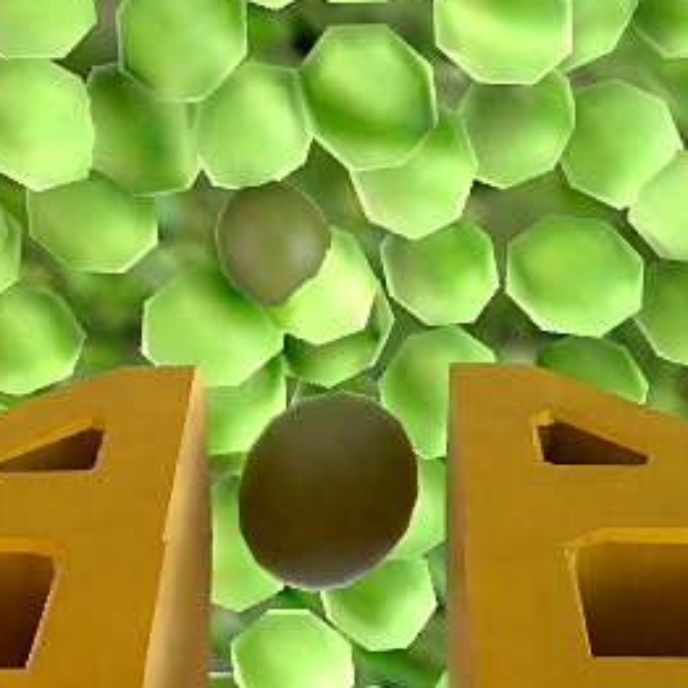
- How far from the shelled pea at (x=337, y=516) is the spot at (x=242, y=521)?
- 0.6 cm
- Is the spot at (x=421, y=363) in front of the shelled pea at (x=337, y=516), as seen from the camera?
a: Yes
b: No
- b
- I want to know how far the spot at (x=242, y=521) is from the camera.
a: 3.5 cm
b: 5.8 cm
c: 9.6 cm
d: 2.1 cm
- c
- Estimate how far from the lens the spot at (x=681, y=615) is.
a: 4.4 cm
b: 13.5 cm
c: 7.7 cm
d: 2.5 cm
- c
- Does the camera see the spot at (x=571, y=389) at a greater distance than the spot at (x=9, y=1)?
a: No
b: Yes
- a
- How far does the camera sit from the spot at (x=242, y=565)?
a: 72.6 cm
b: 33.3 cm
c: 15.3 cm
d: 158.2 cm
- c
